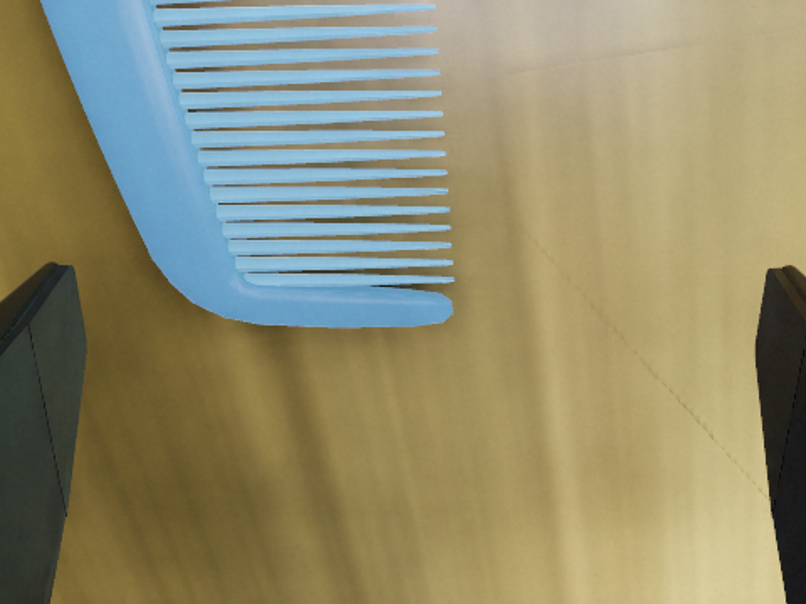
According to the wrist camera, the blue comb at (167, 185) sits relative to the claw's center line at 0.4 in up.
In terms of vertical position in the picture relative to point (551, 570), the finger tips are further up.
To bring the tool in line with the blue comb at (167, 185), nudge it left.
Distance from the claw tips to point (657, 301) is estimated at 2.2 in.
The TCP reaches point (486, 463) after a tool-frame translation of 0.4 in right, 1.8 in down and 1.6 in forward.
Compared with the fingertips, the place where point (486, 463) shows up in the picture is lower.
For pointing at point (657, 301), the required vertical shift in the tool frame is down.
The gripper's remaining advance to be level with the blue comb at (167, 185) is 1.3 in.
